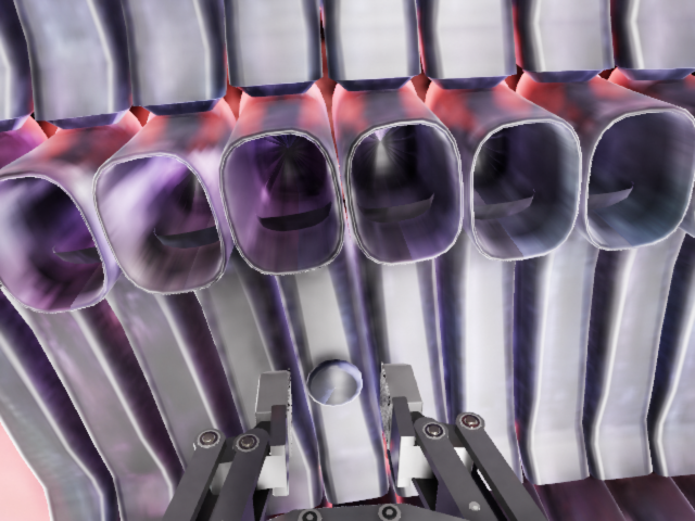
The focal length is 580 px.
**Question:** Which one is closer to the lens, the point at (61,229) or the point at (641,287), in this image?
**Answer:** The point at (61,229).

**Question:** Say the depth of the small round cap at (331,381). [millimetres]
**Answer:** 180 millimeters.

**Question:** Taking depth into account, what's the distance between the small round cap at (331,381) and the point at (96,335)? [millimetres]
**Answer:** 71 millimeters.

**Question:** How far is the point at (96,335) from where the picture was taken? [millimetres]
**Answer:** 172 millimeters.

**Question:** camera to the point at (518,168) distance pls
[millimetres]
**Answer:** 158 millimeters.

